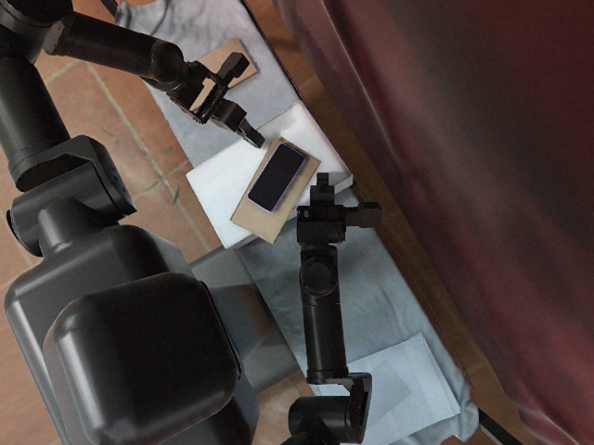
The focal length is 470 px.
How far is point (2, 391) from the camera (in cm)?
173.7
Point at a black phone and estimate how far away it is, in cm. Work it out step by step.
Location: (283, 163)
Endpoints: (258, 205), (294, 149)
Apparent span = √((294 − 258)² + (205 − 149)²) = 67 px
Real span ≈ 16.3 cm
Depth = focal length × real span ÷ apparent span = 470 × 16.3 ÷ 67 = 114.3 cm
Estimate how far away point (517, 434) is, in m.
1.606
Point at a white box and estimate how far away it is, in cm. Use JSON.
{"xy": [223, 179], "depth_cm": 118.0}
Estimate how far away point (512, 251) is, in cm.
97.3
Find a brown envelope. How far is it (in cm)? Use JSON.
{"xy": [261, 227], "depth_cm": 115.7}
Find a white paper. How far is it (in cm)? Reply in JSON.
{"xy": [411, 409], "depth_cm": 120.2}
